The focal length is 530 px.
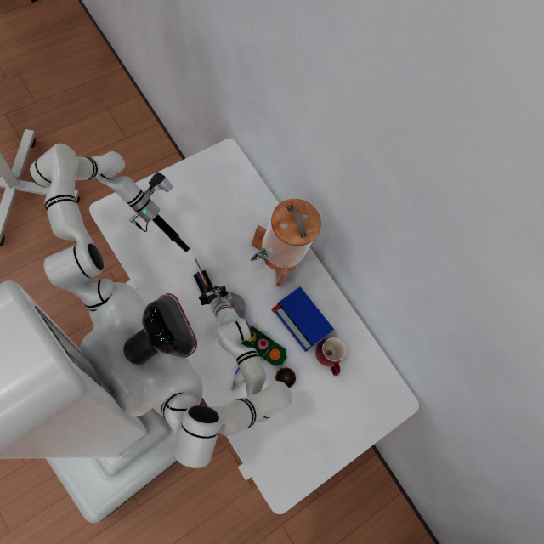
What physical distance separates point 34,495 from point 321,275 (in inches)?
58.71

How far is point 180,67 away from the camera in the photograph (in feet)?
7.10

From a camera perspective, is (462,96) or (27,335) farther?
(462,96)

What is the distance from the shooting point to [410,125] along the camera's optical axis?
3.766 feet

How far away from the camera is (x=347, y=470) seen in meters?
2.39

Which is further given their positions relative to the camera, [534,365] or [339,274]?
[339,274]

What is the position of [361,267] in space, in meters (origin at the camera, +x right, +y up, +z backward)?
(0.283, 0.015, -1.669)

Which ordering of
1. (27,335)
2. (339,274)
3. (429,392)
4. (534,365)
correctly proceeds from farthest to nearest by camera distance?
(339,274) → (429,392) → (534,365) → (27,335)

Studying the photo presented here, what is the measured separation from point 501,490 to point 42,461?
69.69 inches

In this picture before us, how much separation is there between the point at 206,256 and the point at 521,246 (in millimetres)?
1073

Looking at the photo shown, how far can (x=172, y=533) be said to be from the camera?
2.20 meters

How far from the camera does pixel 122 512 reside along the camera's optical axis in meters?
2.20

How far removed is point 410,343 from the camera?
1.64m

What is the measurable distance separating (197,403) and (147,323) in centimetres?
22.3

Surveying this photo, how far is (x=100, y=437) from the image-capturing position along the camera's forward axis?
3.993ft

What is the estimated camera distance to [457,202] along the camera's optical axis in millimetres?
1142

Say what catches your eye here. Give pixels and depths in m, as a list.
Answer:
- clear water dispenser jar [272,245]: 1.641 m
- round wooden lid [300,222]: 1.555 m
- plate [281,359]: 1.756 m
- red cup [325,345]: 1.795 m
- case [297,323]: 1.690 m

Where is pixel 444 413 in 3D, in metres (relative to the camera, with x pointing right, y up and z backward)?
(0.547, -0.450, -1.679)
